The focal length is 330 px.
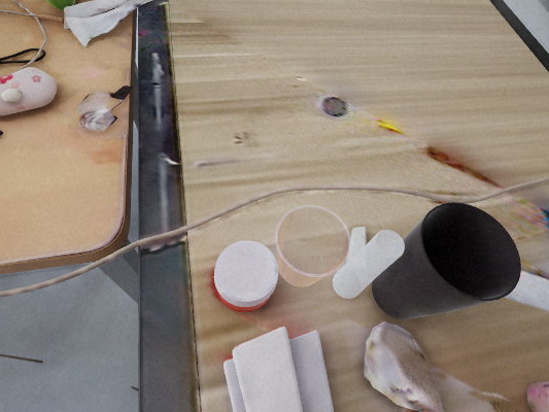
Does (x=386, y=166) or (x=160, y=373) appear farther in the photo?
(x=386, y=166)

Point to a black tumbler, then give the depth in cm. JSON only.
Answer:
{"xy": [485, 258], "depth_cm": 29.9}

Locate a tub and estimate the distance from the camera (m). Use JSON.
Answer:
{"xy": [252, 285], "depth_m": 0.321}

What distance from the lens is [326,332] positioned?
356mm

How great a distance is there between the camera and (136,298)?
2.224 feet

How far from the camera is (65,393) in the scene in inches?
37.25

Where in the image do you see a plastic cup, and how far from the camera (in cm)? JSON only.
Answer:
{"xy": [314, 229], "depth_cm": 37.4}

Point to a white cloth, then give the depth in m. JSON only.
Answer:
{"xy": [89, 27], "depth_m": 0.560}

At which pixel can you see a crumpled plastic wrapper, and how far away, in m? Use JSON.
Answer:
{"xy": [89, 106], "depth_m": 0.494}

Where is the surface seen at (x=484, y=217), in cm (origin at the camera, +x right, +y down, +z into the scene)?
(18.6, 1.0, 28.7)

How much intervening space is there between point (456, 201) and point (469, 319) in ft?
0.533

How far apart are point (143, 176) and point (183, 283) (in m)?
0.151

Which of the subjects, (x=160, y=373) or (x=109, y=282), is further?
(x=109, y=282)

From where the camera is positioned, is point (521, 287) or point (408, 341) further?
point (521, 287)

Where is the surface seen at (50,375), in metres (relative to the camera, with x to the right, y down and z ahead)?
(-0.635, 0.481, 0.964)

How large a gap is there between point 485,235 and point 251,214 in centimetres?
25.2

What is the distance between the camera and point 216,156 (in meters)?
0.453

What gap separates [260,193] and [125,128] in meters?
0.225

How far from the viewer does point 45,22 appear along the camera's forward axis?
575 mm

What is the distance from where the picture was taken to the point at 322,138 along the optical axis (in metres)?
0.490

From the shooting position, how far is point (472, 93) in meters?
0.583

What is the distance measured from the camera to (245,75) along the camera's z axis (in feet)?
1.758
